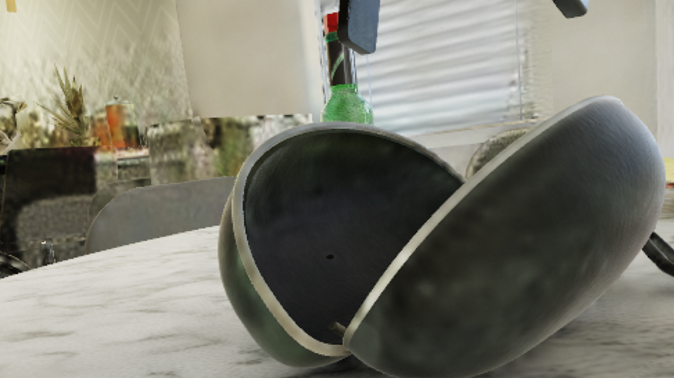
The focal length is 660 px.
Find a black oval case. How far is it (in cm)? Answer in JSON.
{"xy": [430, 243], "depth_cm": 13.6}
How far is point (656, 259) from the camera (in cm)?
22.7
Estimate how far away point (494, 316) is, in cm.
13.9
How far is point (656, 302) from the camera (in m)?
0.216
